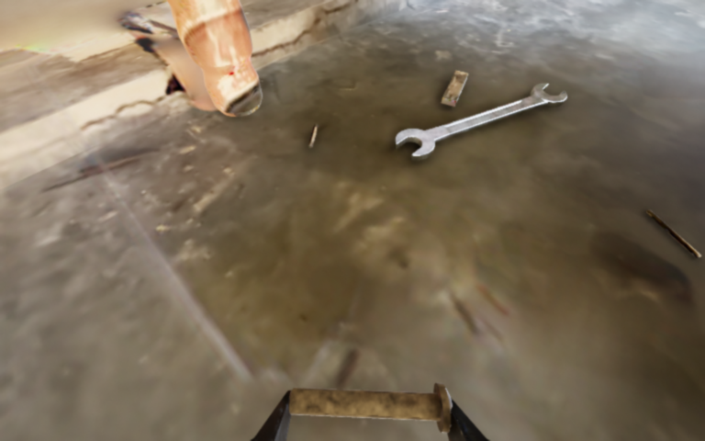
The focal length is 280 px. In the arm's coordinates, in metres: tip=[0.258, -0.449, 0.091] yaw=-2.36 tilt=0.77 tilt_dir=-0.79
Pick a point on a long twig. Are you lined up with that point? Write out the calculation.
Long twig: pixel (653, 217)
Where the gripper would land if lowered straight down: (363, 393)
Gap right in the image ≈ 0.224 m
Gap up in the image ≈ 0.115 m
Image right, in the arm's axes = (cos(yaw), sin(yaw)) = (cos(-2.36), sin(-2.36)) = (-0.710, -0.704)
Image up, in the arm's axes = (-sin(yaw), cos(yaw)) = (0.704, -0.710)
Move = gap right × image right + gap up × image up = 0.224 × (-0.710, -0.704) + 0.115 × (0.704, -0.710) = (-0.078, -0.239) m
Goal = tip + move = (0.258, -0.449) + (-0.078, -0.239) = (0.180, -0.688) m
Distance to move = √((-0.078)² + (-0.239)²) = 0.251 m
Lined up (within 0.02 m)? 0.251 ≥ 0.02, so no
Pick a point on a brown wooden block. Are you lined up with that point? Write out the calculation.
Brown wooden block: pixel (455, 79)
Where the gripper would land if lowered straight down: (363, 393)
Gap right in the image ≈ 0.106 m
Gap up in the image ≈ 0.293 m
Image right, in the arm's axes = (cos(yaw), sin(yaw)) = (cos(-2.36), sin(-2.36)) = (-0.710, -0.704)
Image up, in the arm's axes = (-sin(yaw), cos(yaw)) = (0.704, -0.710)
Move = gap right × image right + gap up × image up = 0.106 × (-0.710, -0.704) + 0.293 × (0.704, -0.710) = (0.131, -0.283) m
Goal = tip + move = (0.258, -0.449) + (0.131, -0.283) = (0.389, -0.732) m
Distance to move = √(0.131² + (-0.283)²) = 0.312 m
Lined up (within 0.02 m)? 0.312 ≥ 0.02, so no
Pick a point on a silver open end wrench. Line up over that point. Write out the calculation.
Silver open end wrench: pixel (451, 130)
Where the gripper would land if lowered straight down: (363, 393)
Gap right in the image ≈ 0.086 m
Gap up in the image ≈ 0.212 m
Image right, in the arm's axes = (cos(yaw), sin(yaw)) = (cos(-2.36), sin(-2.36)) = (-0.710, -0.704)
Image up, in the arm's axes = (-sin(yaw), cos(yaw)) = (0.704, -0.710)
Move = gap right × image right + gap up × image up = 0.086 × (-0.710, -0.704) + 0.212 × (0.704, -0.710) = (0.088, -0.211) m
Goal = tip + move = (0.258, -0.449) + (0.088, -0.211) = (0.346, -0.660) m
Distance to move = √(0.088² + (-0.211)²) = 0.229 m
Lined up before the move (within 0.02 m)? 0.229 ≥ 0.02, so no
